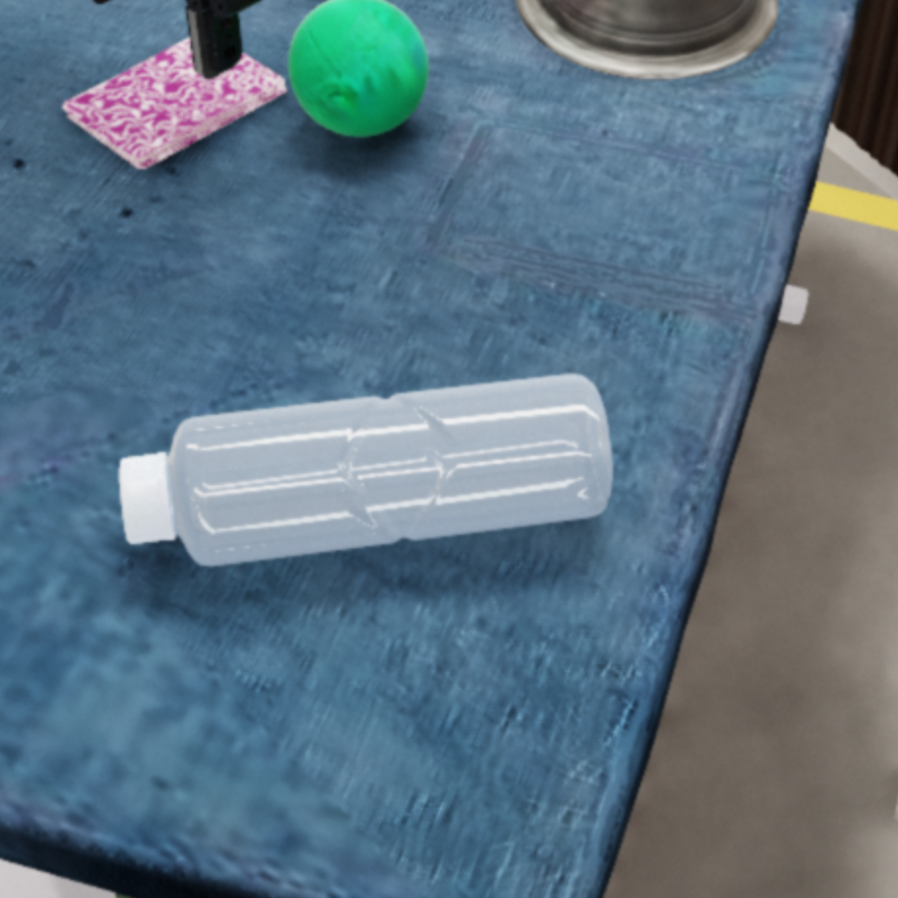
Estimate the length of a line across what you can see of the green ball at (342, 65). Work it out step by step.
Real size ≈ 6.3 cm
Edge pixels: (289, 65), (427, 65)
Size in the image = 427 - 289 = 138 px
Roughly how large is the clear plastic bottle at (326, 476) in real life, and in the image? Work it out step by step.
Real size ≈ 15.8 cm
Edge pixels: (169, 496), (608, 441)
Size in the image = sqrt((608 - 169)^2 + (496 - 441)^2) = 442 px
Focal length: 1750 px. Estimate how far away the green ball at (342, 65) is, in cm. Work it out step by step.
Distance from the camera = focal length * real size / size in the image = 1750 * 6.3 / 138 = 79.9 cm
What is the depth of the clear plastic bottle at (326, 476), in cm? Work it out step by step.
Distance from the camera = focal length * real size / size in the image = 1750 * 15.8 / 442 = 62.6 cm
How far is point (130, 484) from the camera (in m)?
0.623
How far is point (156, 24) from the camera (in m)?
0.873
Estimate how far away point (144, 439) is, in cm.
69.3
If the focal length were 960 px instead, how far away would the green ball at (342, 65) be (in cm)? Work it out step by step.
Distance from the camera = focal length * real size / size in the image = 960 * 6.3 / 138 = 43.8 cm
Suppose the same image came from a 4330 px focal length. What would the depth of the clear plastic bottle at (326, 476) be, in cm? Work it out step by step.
Distance from the camera = focal length * real size / size in the image = 4330 * 15.8 / 442 = 154.8 cm
